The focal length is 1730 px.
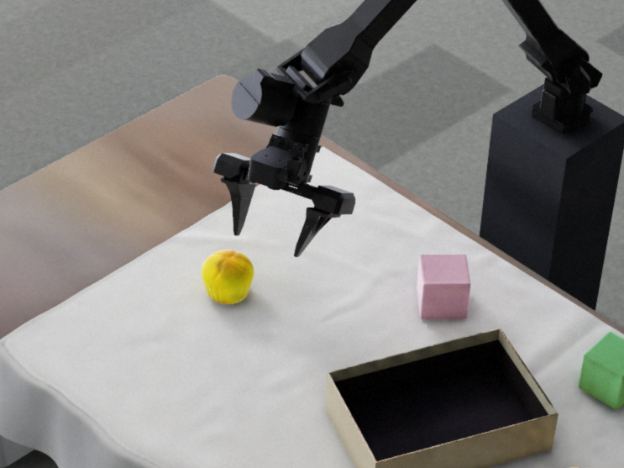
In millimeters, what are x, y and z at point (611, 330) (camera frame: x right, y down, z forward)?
(395, 127, 2284)

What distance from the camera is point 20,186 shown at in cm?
248.5

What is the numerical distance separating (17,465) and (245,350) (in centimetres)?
98.3

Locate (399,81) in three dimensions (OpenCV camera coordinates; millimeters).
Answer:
(201, -352, 3988)

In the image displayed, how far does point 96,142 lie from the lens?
2566 millimetres

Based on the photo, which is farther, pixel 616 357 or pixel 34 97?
pixel 34 97

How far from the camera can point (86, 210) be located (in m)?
2.448

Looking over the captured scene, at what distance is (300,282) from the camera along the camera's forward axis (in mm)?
2342

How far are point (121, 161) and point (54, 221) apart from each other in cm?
15.9

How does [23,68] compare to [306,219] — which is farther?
[23,68]

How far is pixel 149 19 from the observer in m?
4.155

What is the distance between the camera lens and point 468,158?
12.390 ft

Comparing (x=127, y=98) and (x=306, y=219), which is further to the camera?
(x=127, y=98)

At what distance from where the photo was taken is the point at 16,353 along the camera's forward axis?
222.9 cm

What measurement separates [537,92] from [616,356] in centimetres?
54.3

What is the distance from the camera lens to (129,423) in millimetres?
2140

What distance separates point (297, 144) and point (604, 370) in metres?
0.482
